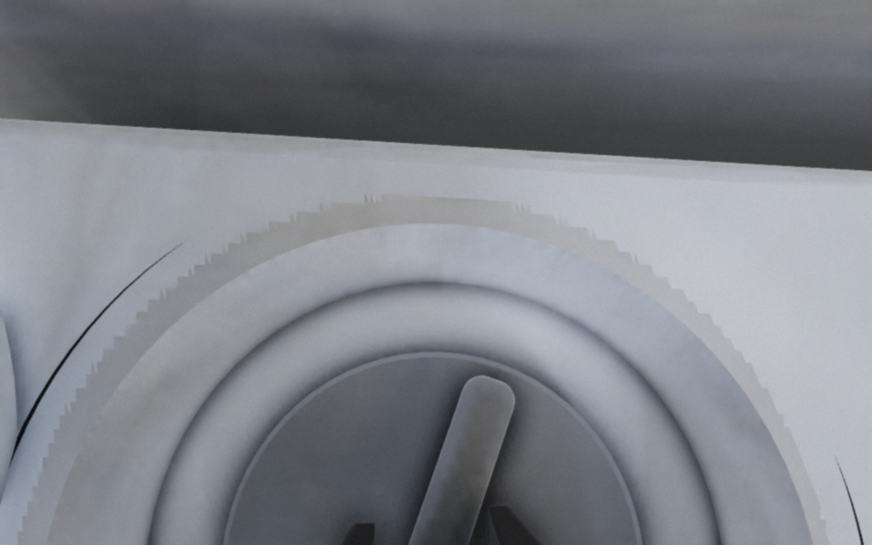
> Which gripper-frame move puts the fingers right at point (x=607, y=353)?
Right by 1.3 inches; up by 0.4 inches; forward by 1.4 inches
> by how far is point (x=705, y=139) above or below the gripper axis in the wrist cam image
Up by 1.4 inches
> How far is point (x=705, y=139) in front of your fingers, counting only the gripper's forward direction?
Approx. 3.1 inches
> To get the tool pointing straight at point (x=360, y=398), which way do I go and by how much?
Left by 0.4 inches; up by 0.3 inches
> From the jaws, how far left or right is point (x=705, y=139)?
Right by 2.4 inches
